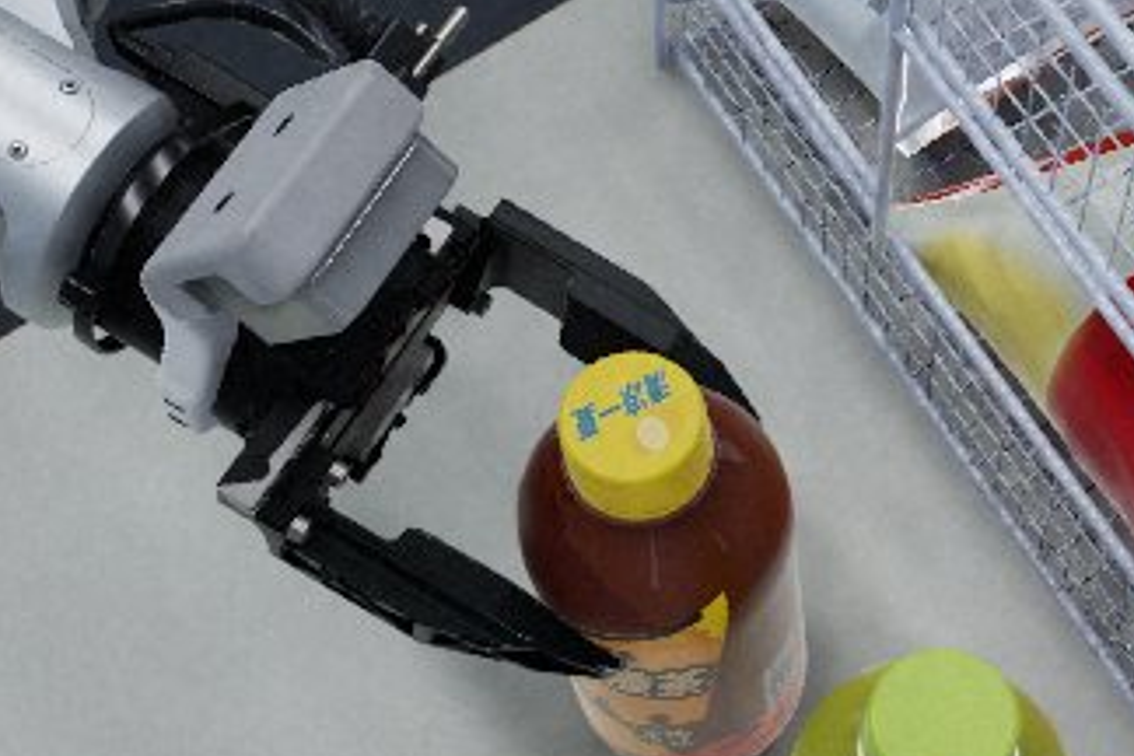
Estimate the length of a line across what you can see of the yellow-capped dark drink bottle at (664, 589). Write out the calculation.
Actual size ≈ 5.2 cm
Edge pixels: (560, 615), (797, 557)
Size in the image = √((797 - 560)² + (615 - 557)²) = 244 px
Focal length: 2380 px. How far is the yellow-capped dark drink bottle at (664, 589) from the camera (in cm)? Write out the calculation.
Depth = focal length · actual size / size in the image = 2380 · 5.2 / 244 = 50.7 cm
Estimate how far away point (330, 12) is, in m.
0.459
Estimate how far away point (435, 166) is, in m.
0.451
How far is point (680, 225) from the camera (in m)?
0.675
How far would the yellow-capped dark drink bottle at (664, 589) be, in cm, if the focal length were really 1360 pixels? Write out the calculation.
Depth = focal length · actual size / size in the image = 1360 · 5.2 / 244 = 29.0 cm
